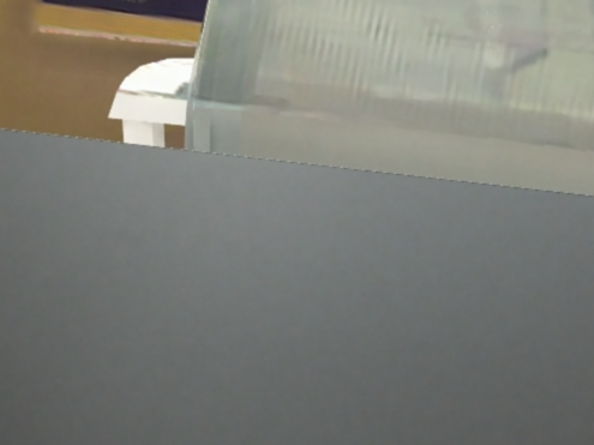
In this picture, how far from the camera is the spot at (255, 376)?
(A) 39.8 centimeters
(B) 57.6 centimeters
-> A
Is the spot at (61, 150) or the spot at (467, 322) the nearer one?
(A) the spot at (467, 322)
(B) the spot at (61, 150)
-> A
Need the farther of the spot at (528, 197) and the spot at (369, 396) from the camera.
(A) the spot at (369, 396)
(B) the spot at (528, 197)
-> B
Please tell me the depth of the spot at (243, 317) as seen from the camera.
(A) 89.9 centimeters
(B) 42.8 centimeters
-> B
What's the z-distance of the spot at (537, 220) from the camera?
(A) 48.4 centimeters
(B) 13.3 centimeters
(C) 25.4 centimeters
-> A
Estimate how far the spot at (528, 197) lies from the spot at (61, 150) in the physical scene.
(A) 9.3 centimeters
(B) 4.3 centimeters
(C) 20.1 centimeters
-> C
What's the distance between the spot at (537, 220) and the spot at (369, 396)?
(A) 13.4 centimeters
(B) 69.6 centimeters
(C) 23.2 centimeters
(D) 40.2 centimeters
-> A
